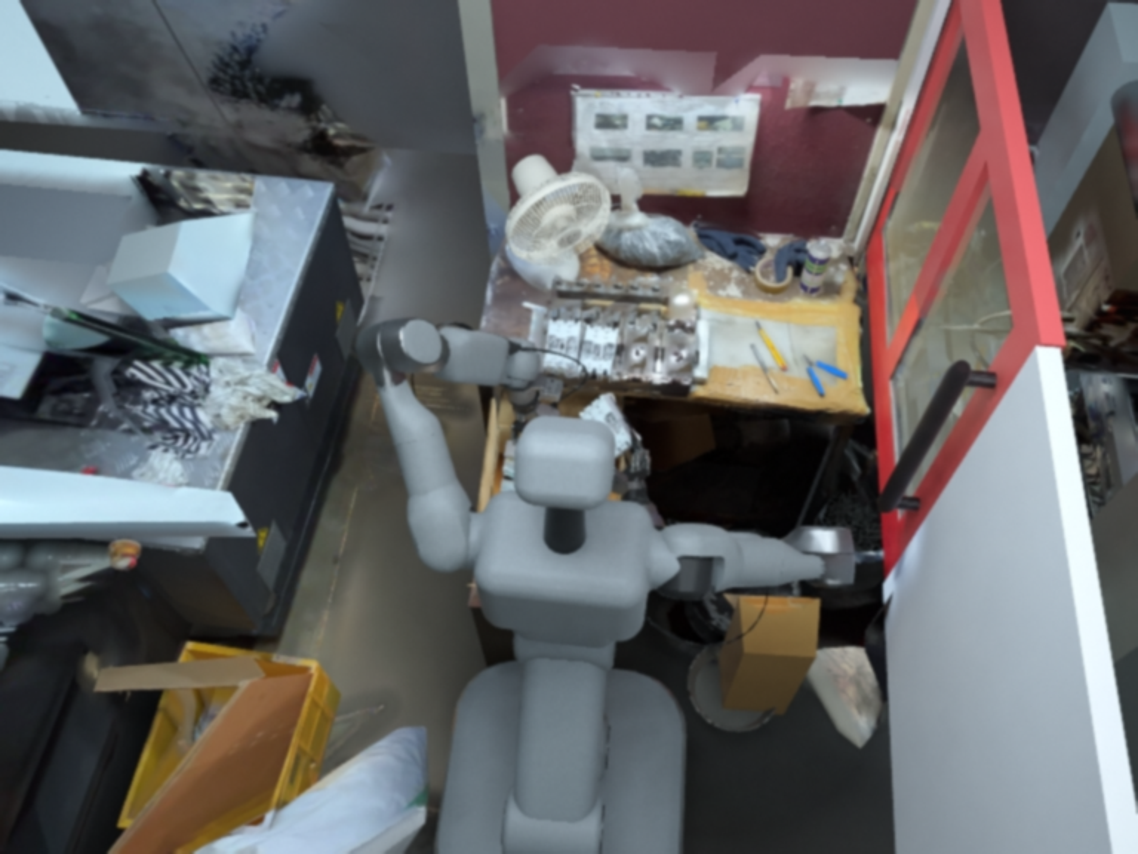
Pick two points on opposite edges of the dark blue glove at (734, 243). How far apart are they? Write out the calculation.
True size ≈ 17.3 cm
Edges: (706, 226), (761, 259)
Size in the image = √((761 − 706)² + (259 − 226)²) = 64 px
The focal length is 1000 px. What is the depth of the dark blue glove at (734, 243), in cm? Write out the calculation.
Depth = focal length × true size / size in the image = 1000 × 17.3 / 64 = 270.3 cm
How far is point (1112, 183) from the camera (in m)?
2.02
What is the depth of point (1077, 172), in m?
2.15
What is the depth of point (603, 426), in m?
1.56
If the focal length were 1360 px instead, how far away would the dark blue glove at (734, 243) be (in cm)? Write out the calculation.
Depth = focal length × true size / size in the image = 1360 × 17.3 / 64 = 367.6 cm
